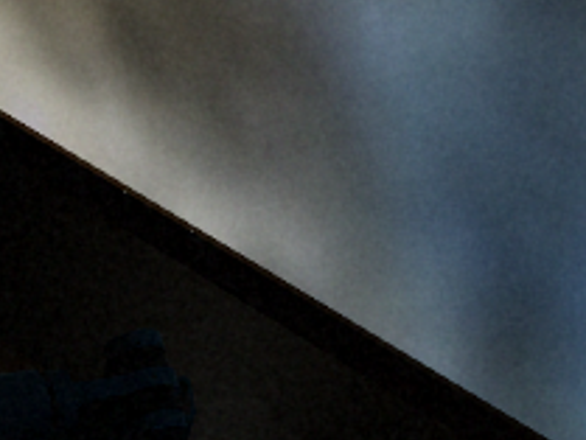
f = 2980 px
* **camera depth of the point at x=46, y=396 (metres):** 2.74
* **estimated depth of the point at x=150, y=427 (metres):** 2.76
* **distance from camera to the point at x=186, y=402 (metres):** 2.96
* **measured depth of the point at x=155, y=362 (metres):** 2.79
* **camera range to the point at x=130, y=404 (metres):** 2.78
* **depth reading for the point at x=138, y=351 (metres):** 2.80
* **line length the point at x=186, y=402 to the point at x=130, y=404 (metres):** 0.18
